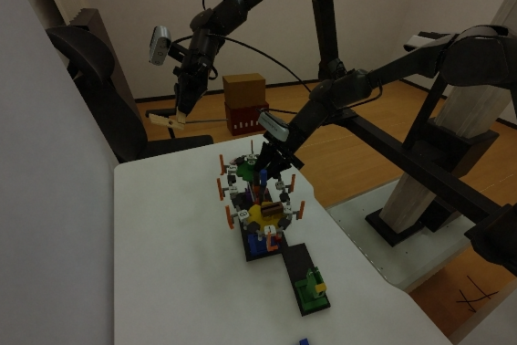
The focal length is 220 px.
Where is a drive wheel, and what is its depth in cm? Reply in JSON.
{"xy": [255, 214], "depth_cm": 46.5}
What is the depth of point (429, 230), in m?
1.08
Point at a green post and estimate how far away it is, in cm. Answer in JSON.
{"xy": [310, 291], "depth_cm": 46.1}
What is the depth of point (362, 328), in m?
0.46
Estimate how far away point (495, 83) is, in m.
0.29
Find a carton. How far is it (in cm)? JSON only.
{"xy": [243, 97], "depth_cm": 211.1}
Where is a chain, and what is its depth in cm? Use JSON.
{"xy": [266, 231], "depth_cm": 42.5}
